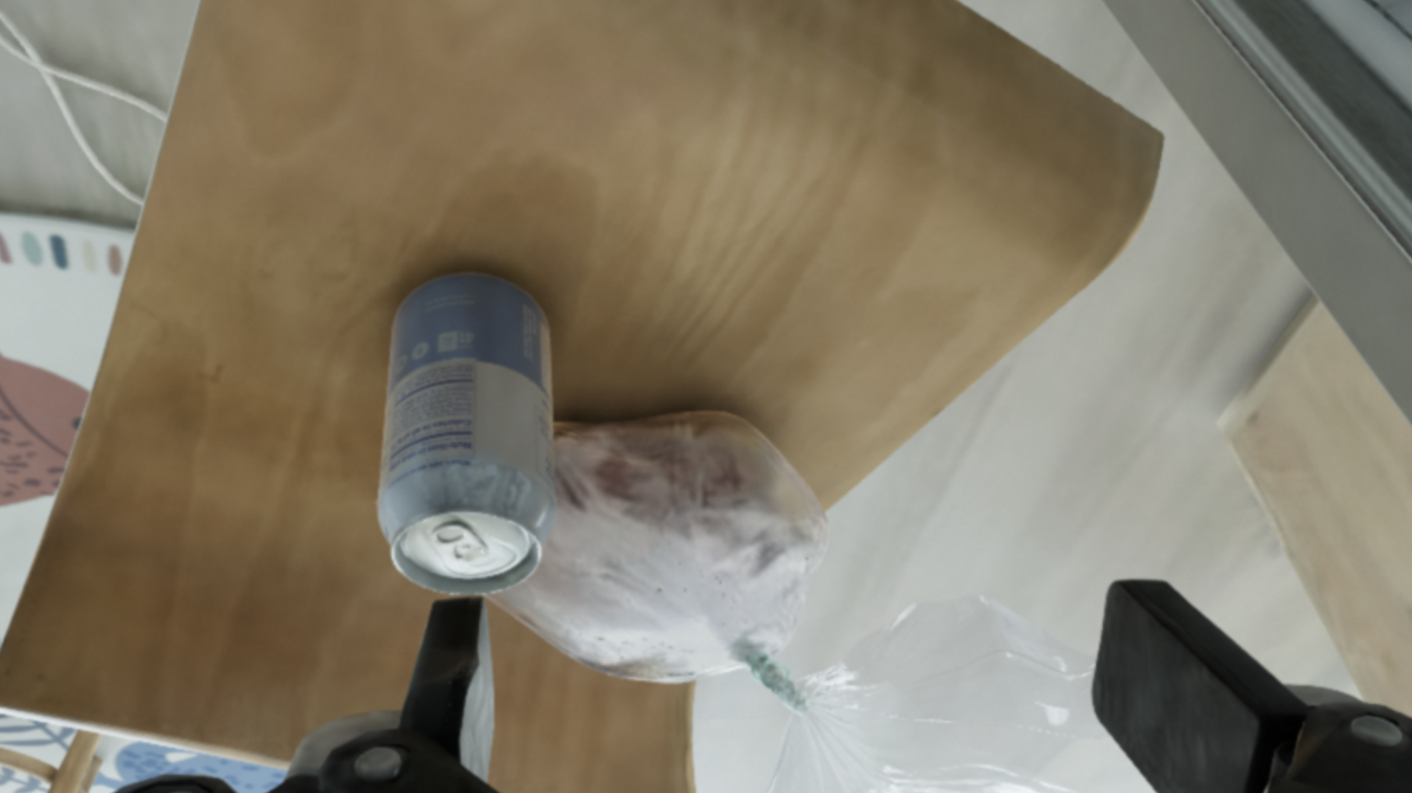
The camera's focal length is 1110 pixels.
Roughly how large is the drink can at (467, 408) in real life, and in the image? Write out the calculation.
True size ≈ 12.8 cm
Opposite edges: (467, 272), (467, 594)
Size in pixels = 594 − 272 = 322 px
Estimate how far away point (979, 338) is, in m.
0.484
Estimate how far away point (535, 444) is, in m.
0.409
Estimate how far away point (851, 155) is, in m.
0.411
